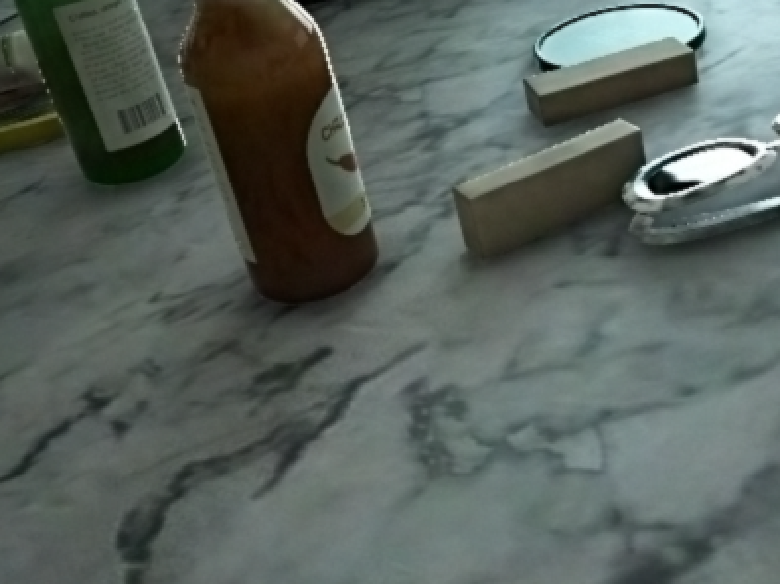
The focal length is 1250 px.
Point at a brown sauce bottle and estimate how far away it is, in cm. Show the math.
Position in the image: (271, 93)
Edges: (184, 82), (323, 41)
Size in the image = sqrt((323 - 184)^2 + (82 - 41)^2) = 145 px
True size ≈ 4.8 cm
Distance from the camera = focal length * true size / size in the image = 1250 * 4.8 / 145 = 41.4 cm
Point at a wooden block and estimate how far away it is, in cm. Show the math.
Position in the image: (551, 192)
Edges: (460, 227), (643, 151)
Size in the image = sqrt((643 - 460)^2 + (227 - 151)^2) = 198 px
True size ≈ 7.5 cm
Distance from the camera = focal length * true size / size in the image = 1250 * 7.5 / 198 = 47.3 cm
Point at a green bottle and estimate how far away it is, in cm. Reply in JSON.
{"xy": [127, 115], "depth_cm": 55.4}
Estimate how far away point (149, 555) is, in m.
0.344
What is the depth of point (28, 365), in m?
0.444
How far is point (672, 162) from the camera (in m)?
0.461
